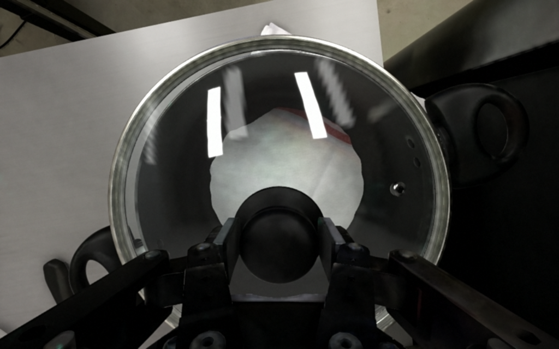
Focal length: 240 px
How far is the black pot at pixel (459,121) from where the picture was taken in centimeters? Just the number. 18.2
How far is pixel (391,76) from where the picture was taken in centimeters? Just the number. 15.6
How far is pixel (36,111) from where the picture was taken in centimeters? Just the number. 30.1
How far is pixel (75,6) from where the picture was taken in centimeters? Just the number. 112.2
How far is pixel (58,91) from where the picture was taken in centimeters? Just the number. 29.6
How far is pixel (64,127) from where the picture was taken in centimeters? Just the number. 30.3
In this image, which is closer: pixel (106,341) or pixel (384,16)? pixel (106,341)
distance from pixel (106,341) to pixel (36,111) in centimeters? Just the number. 36.3
